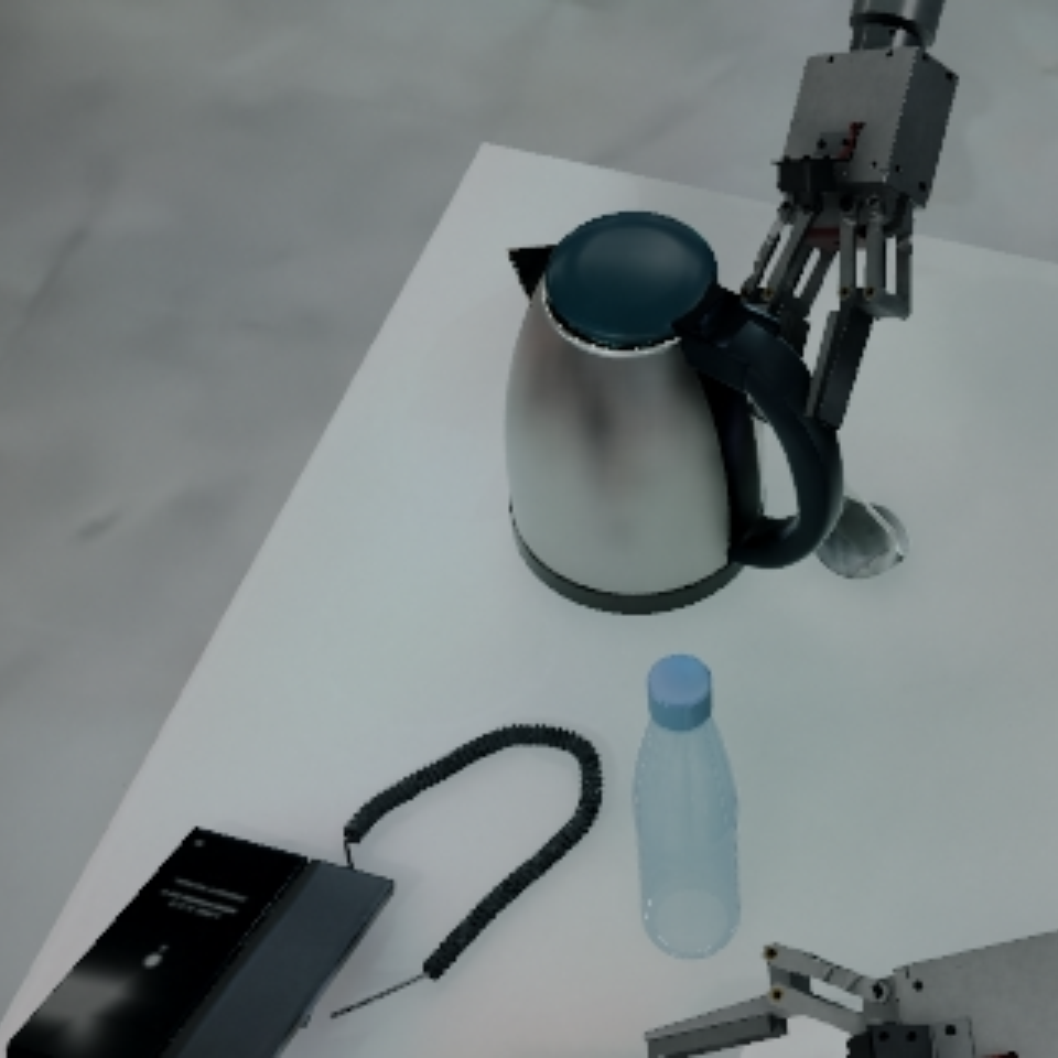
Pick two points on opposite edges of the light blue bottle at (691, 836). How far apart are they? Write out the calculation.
Real size ≈ 5.3 cm
Opposite edges: (635, 836), (740, 836)
Apparent size = 740 - 635 = 105 px
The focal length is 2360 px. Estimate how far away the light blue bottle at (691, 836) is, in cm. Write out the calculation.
Depth = focal length × real size / apparent size = 2360 × 5.3 / 105 = 119.1 cm
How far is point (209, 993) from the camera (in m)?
1.18
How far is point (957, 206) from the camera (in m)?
2.75
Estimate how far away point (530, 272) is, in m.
1.35
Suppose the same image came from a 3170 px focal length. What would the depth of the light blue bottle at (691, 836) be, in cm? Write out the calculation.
Depth = focal length × real size / apparent size = 3170 × 5.3 / 105 = 160.0 cm
